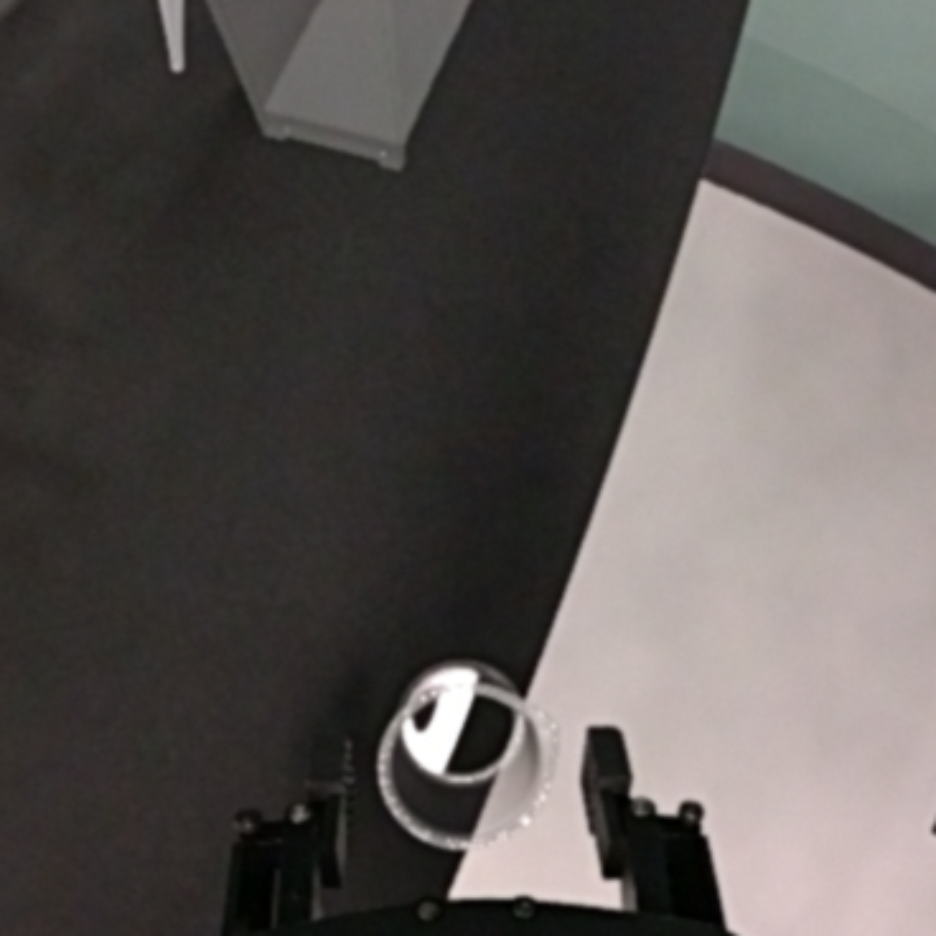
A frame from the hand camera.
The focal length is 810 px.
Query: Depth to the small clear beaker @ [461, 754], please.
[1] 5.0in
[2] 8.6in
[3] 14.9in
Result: 2
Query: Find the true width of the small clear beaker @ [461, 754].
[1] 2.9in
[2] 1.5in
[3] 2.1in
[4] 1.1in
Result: 2
